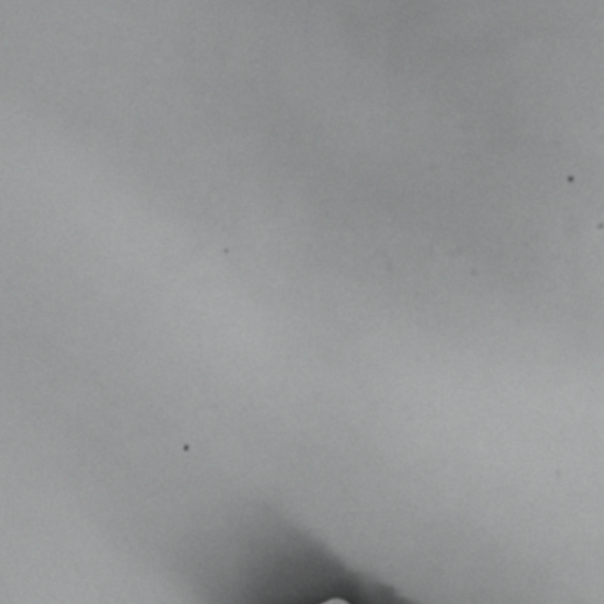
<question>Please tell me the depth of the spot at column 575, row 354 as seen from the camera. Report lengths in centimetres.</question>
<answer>Somewhere near 27.8 centimetres.</answer>
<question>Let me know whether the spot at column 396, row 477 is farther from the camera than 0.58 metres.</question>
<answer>No</answer>
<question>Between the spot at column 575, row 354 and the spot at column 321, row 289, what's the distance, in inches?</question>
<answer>Around 3.5 inches.</answer>
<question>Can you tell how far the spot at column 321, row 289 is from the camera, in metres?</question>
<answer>Maybe 0.310 metres.</answer>
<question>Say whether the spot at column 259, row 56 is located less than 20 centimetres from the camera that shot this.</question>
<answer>No</answer>
